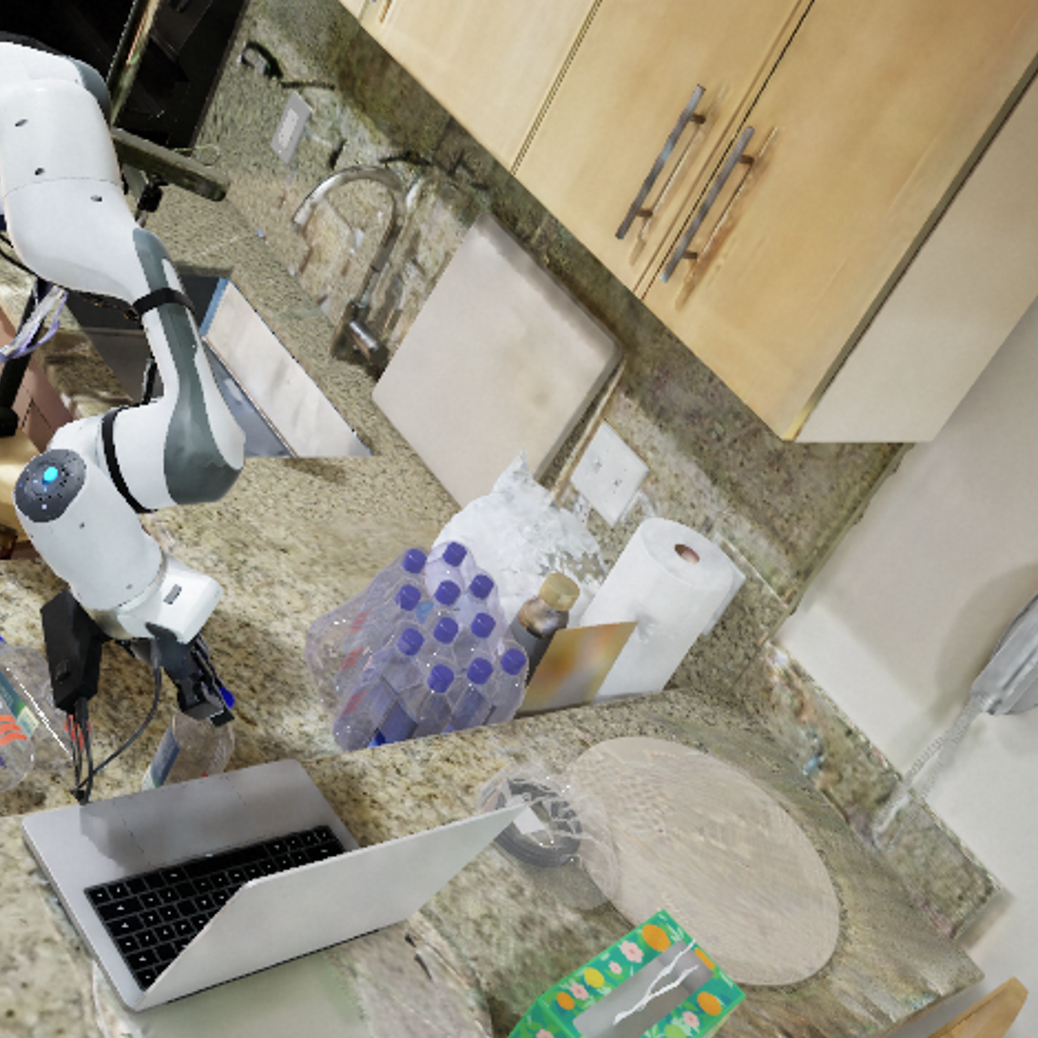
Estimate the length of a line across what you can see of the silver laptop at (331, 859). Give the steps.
Physical size: about 39.5 cm
Endpoints: (71, 917), (513, 820)
Size in the image = sqrt((513 - 71)^2 + (917 - 820)^2) = 453 px
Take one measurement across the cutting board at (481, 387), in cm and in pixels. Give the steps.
Physical size: about 38.0 cm
Endpoints: (429, 466), (555, 277)
Size in the image = sqrt((555 - 429)^2 + (466 - 277)^2) = 227 px
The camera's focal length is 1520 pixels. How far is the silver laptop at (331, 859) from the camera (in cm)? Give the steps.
Depth = focal length * physical size / size in the image = 1520 * 39.5 / 453 = 132.5 cm
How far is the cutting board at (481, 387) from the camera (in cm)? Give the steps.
Depth = focal length * physical size / size in the image = 1520 * 38.0 / 227 = 254.4 cm
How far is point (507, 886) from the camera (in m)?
1.63
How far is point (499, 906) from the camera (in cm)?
160.4
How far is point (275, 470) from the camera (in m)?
2.27
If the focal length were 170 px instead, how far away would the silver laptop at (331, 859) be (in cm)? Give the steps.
Depth = focal length * physical size / size in the image = 170 * 39.5 / 453 = 14.8 cm
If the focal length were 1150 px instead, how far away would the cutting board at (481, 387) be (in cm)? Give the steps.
Depth = focal length * physical size / size in the image = 1150 * 38.0 / 227 = 192.5 cm
